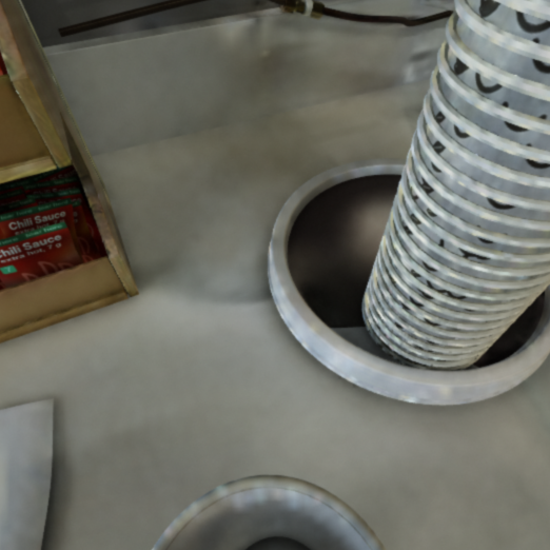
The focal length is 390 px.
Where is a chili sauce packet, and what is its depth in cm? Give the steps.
Location: (40, 253)
Opposite edges: (21, 234), (35, 278)
Size in pixels = √((35 - 21)² + (278 - 234)²) = 46 px
Physical size ≈ 3.3 cm
Depth = focal length × physical size / size in pixels = 390 × 3.3 / 46 = 28.0 cm
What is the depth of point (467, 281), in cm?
18.1
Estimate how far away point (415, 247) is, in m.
0.19
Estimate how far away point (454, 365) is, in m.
0.25
